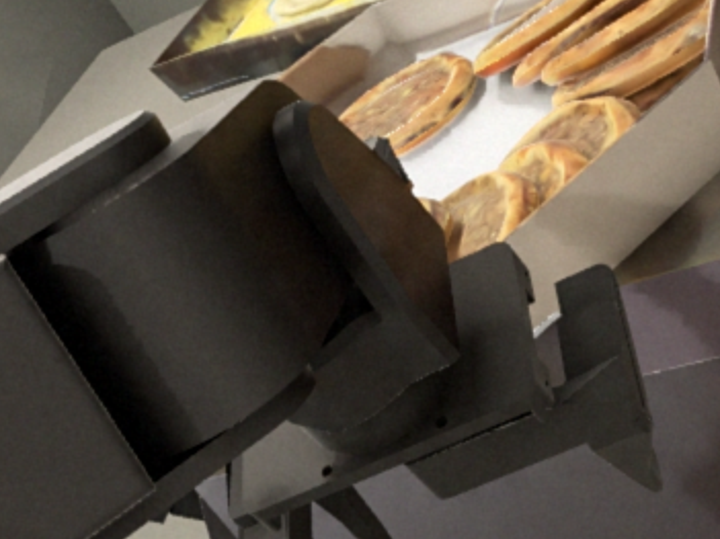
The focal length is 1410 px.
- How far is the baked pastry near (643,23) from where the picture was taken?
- roughly 69.2 centimeters
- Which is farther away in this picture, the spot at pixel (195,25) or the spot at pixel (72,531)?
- the spot at pixel (195,25)
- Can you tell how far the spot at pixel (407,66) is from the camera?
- roughly 92.2 centimeters
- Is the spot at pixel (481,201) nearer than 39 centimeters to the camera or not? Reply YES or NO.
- NO
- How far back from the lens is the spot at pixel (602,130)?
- roughly 64.4 centimeters
